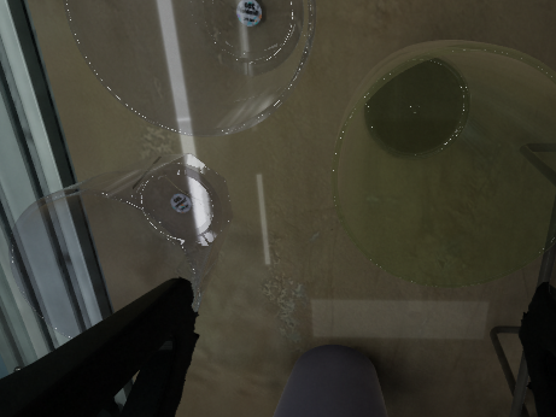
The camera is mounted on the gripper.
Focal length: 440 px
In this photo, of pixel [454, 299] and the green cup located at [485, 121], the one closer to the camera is the green cup located at [485, 121].
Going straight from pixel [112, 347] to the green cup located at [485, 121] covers 19.2 centimetres.
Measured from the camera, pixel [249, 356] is 32.2 centimetres away.
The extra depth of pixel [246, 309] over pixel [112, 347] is 23.5 centimetres.
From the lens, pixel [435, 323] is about 28.5 centimetres away.
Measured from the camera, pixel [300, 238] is 27.6 centimetres away.
